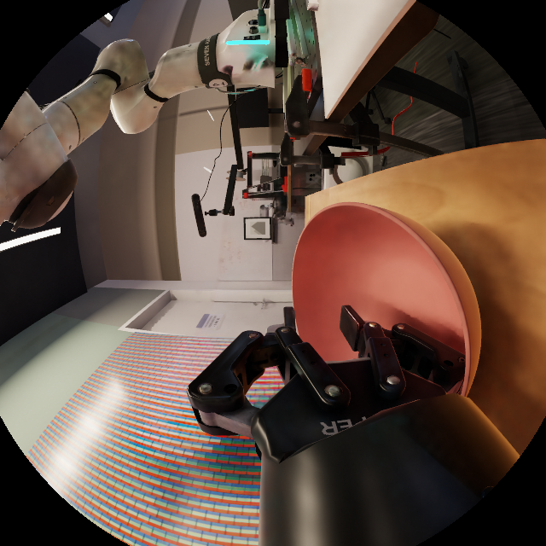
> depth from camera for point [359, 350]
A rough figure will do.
About 13 centimeters.
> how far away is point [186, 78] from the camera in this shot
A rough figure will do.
About 26 centimeters.
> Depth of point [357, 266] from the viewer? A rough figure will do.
About 18 centimeters.
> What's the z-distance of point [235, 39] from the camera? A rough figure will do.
About 20 centimeters.
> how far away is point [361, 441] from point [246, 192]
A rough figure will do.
About 204 centimeters.
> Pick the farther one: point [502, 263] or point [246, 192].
Point [246, 192].
